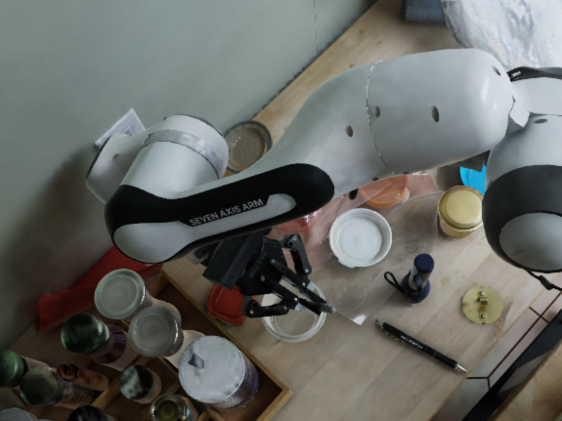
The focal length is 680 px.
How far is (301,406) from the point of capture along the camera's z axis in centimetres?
97.9

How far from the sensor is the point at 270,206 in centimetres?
64.0

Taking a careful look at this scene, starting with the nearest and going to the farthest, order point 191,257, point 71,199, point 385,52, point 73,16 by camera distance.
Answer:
point 73,16 < point 191,257 < point 71,199 < point 385,52

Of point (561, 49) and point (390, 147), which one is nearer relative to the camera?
point (390, 147)

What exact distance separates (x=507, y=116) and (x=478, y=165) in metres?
0.061

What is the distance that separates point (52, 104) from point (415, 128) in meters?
0.422

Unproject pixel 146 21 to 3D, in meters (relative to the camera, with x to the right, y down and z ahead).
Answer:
(-0.158, -0.223, 0.797)

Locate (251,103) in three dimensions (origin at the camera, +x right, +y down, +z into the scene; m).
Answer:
(-0.049, -0.180, 1.137)

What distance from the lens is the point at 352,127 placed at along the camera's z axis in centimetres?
60.3

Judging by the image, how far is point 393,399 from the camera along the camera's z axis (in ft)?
3.181

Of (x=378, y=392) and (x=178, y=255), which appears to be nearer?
(x=178, y=255)

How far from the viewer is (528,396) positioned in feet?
3.289

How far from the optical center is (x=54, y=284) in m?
1.032

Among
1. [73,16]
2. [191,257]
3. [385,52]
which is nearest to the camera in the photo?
[73,16]

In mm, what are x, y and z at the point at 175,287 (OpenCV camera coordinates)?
(-157, 115, 1009)

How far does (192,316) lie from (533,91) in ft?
2.030

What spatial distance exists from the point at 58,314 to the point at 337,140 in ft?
1.800

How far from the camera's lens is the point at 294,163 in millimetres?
616

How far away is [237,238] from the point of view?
2.610 ft

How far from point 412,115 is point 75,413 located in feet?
2.028

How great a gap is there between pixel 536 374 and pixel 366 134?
601mm

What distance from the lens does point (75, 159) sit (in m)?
0.868

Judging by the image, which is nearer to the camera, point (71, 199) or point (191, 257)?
point (191, 257)
